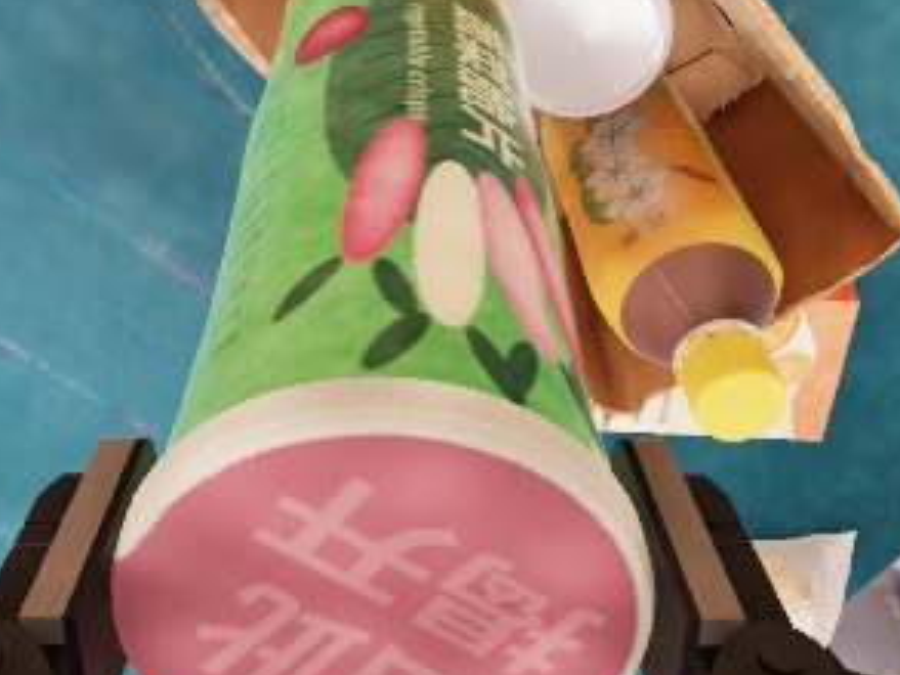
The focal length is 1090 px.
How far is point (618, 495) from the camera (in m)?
0.130
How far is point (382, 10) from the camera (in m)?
0.238
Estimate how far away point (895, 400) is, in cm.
60.4
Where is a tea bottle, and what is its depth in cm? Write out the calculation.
Location: (686, 216)
Edges: (578, 252), (736, 192)
Span in pixels = √((736 - 578)² + (252 - 192)²) = 169 px
Real span ≈ 6.2 cm
Depth = focal length · real span / span in pixels = 1090 · 6.2 / 169 = 40.0 cm
